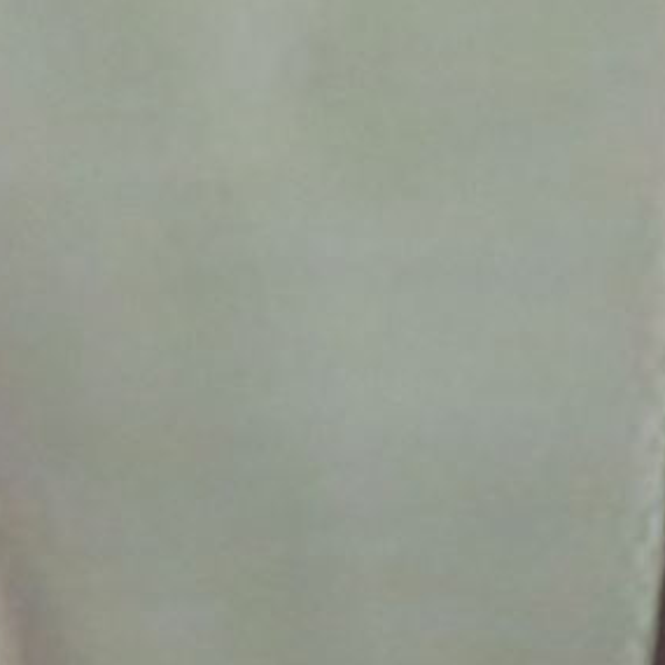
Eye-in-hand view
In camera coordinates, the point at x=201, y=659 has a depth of 69 mm.
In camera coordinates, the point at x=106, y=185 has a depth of 54 mm.
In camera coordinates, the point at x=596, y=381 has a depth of 61 mm.
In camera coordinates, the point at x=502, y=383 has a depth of 61 mm.
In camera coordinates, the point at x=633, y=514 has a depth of 65 mm.
